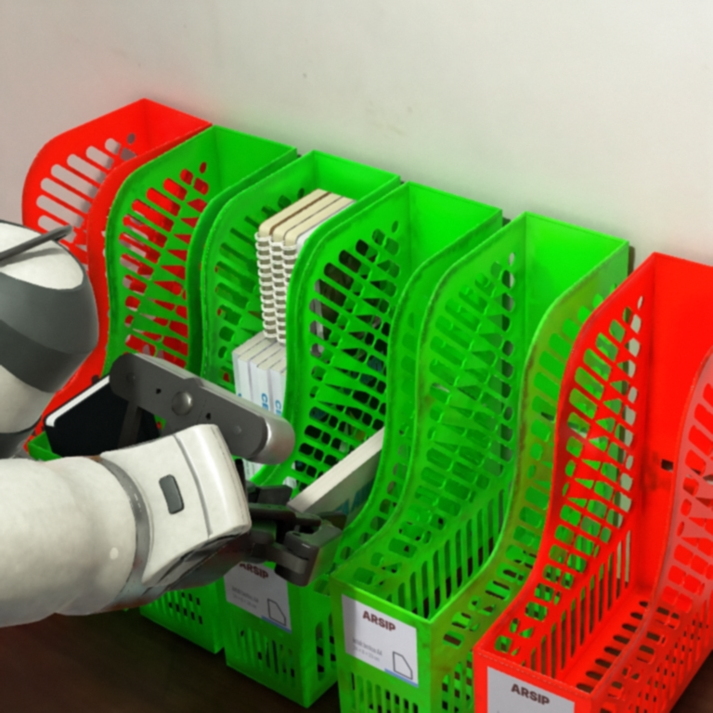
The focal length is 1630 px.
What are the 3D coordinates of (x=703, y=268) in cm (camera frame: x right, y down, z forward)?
(22.8, -5.8, 107.1)

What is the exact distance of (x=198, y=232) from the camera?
3.869ft

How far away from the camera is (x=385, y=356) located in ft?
4.137

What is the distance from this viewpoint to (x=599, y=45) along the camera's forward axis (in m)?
1.055

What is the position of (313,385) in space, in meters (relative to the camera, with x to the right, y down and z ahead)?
(-0.031, 0.021, 1.173)

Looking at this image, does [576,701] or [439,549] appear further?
[439,549]

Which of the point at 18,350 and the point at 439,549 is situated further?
the point at 439,549

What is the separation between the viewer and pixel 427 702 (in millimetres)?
1071

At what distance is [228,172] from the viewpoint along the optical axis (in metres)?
1.304

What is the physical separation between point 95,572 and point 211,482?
0.258 ft

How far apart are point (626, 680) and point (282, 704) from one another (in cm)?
26.3

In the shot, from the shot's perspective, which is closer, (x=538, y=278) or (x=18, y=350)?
(x=18, y=350)

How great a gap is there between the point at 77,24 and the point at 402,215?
35.4 centimetres

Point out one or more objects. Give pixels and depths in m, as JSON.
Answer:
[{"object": "green basket", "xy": [261, 157], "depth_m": 1.274}, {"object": "small spiral notebook", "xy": [279, 218], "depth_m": 1.198}, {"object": "red basket", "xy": [668, 537], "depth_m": 1.011}]

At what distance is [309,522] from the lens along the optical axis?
1.041 metres

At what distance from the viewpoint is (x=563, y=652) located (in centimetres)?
118.7

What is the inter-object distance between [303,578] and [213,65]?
18.63 inches

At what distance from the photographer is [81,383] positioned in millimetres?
1285
